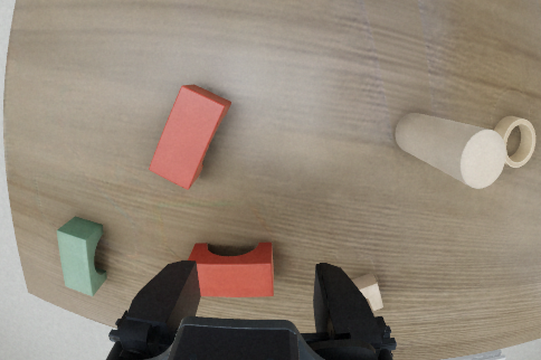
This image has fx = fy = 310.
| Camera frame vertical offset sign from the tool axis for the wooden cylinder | up |
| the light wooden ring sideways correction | right 198 millimetres |
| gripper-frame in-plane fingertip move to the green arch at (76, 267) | left 154 millimetres and down 54 millimetres |
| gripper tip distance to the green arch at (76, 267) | 178 millimetres |
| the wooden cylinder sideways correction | right 104 millimetres |
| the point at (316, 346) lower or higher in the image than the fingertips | lower |
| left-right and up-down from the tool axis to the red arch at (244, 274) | left 12 millimetres and down 42 millimetres |
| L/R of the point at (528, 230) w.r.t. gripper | right |
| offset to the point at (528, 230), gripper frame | right 264 millimetres, down 47 millimetres and forward 99 millimetres |
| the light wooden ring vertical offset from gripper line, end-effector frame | up 65 millimetres |
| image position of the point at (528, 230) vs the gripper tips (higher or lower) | higher |
